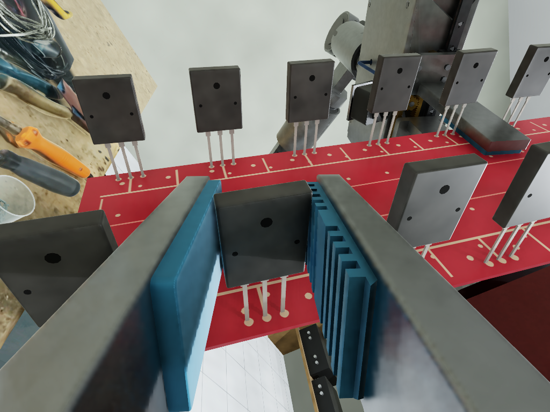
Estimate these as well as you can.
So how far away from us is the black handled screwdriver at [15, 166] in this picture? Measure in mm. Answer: Close to 396 millimeters.
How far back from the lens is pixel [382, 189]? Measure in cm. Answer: Around 15.0 centimeters.
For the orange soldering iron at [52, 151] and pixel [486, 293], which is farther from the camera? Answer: Looks like the orange soldering iron at [52, 151].
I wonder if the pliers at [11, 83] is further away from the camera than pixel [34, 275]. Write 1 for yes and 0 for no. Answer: 1
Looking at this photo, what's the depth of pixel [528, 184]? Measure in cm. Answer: 9.1 centimeters, roughly.
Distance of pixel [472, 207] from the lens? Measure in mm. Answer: It's roughly 141 millimeters from the lens.
